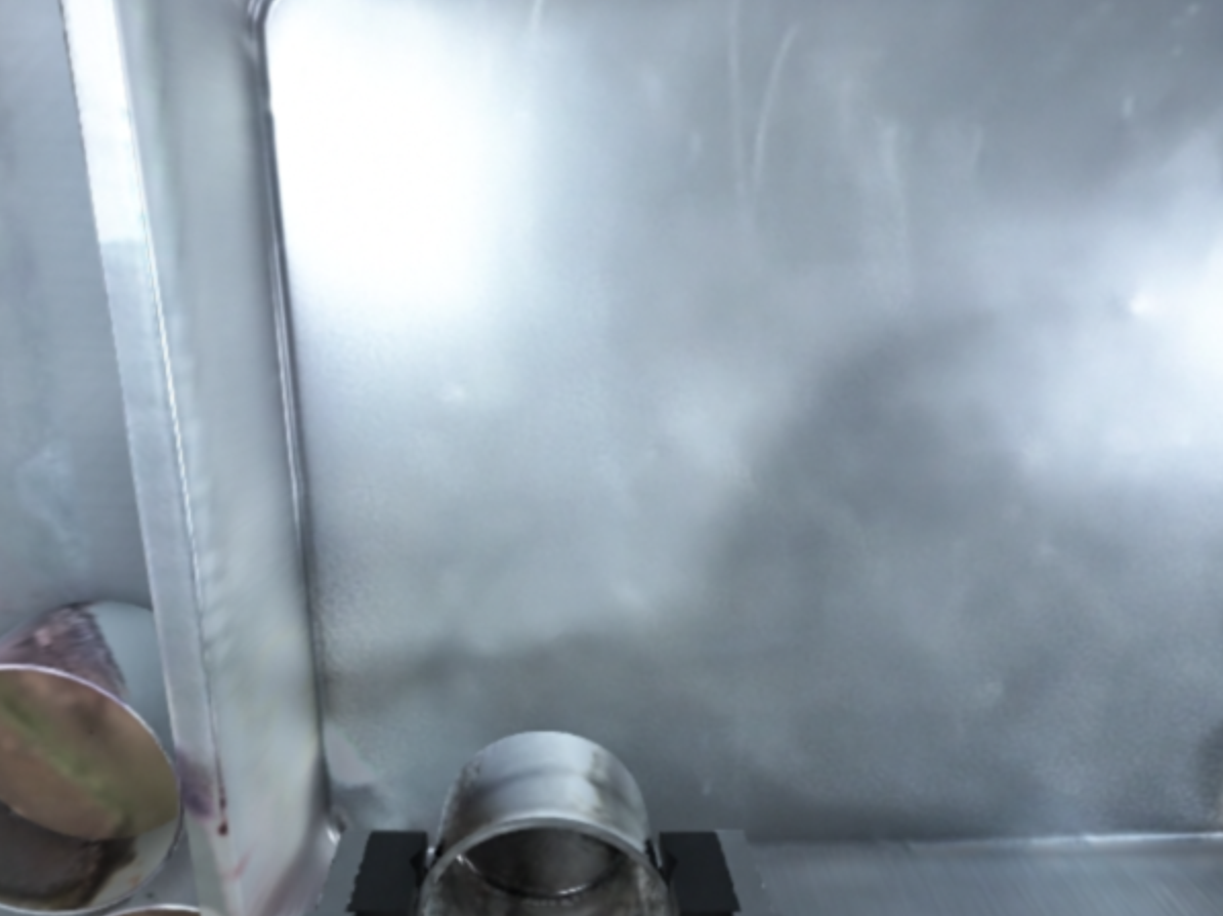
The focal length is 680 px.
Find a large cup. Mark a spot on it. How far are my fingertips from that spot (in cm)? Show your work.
Where the fingertips would meet: pixel (543, 852), depth ≈ 12.6 cm
Large cup: pixel (76, 761), depth ≈ 17.2 cm
Forward = object depth − fingertip depth = 17.2 − 12.6 = 4.6 cm
Right of the fingertips ≈ -11.7 cm
Down from the fingertips ≈ 0.8 cm
Total distance = √(forward² + right² + down²) = √(4.6² + (-11.7)² + 0.8²) = 12.6 cm
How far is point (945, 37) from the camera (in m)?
0.15
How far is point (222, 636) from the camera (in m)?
0.14
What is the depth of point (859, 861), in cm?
18.7
